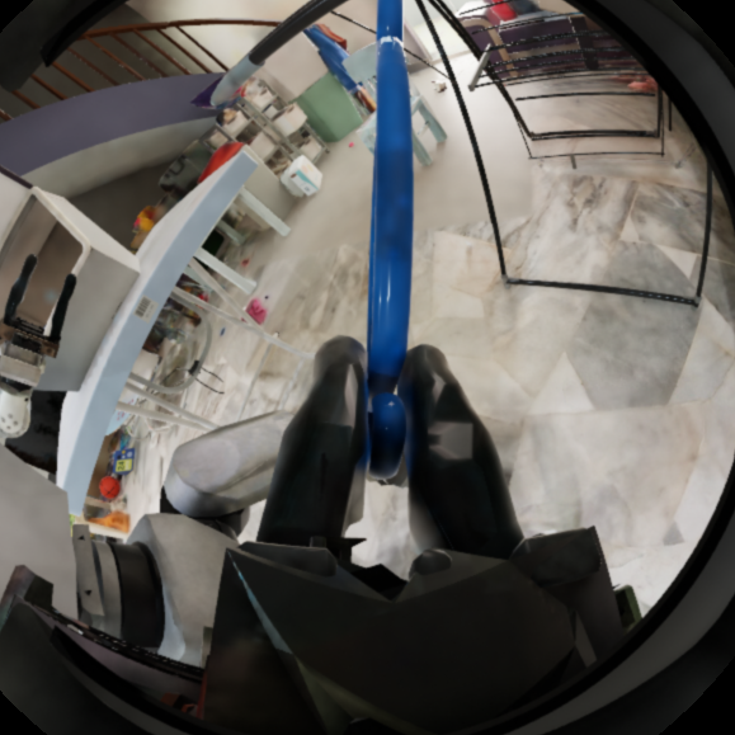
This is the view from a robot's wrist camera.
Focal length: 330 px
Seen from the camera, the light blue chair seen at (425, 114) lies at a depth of 52.2 inches.
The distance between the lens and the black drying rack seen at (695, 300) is 21.0 inches.
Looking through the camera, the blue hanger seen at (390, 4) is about 2.1 inches away.
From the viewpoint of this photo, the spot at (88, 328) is 20.1 inches away.
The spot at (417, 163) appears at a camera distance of 58.7 inches.
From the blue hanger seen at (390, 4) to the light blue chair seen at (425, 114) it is 69.0 inches.
